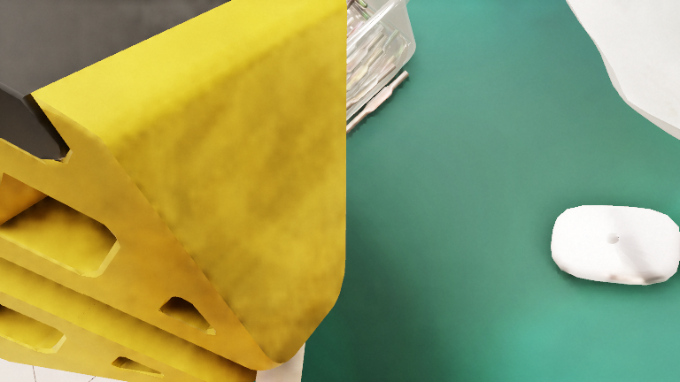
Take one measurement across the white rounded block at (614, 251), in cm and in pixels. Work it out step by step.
Real size: about 2.3 cm
Opposite edges: (613, 282), (618, 206)
Size in the image = sqrt((618 - 613)^2 + (282 - 206)^2) = 76 px
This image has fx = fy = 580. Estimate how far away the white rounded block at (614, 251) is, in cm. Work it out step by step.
Distance = focal length * real size / size in the image = 580 * 2.3 / 76 = 17.6 cm
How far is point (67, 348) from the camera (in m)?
0.071
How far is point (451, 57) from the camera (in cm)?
23.9
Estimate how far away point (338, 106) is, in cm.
6.3
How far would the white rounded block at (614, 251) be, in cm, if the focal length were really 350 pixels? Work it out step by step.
Distance = focal length * real size / size in the image = 350 * 2.3 / 76 = 10.6 cm
